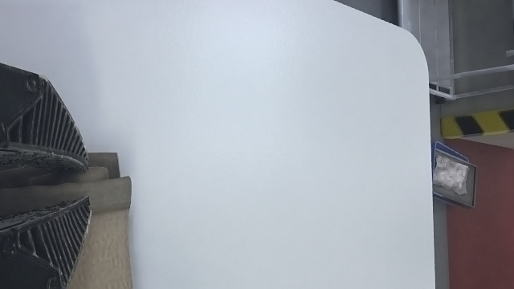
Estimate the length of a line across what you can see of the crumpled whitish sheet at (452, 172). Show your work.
True size ≈ 11.2 cm
Edge pixels: (446, 188), (457, 163)
Size in pixels = √((457 − 446)² + (188 − 163)²) = 27 px
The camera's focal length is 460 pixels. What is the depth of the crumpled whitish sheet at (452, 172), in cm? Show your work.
Distance from the camera = focal length × true size / size in pixels = 460 × 11.2 / 27 = 190.8 cm
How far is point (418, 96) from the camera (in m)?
0.43
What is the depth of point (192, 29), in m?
0.28
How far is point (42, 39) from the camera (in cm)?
22.4
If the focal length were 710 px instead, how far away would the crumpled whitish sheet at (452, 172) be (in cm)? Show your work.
Distance from the camera = focal length × true size / size in pixels = 710 × 11.2 / 27 = 294.5 cm
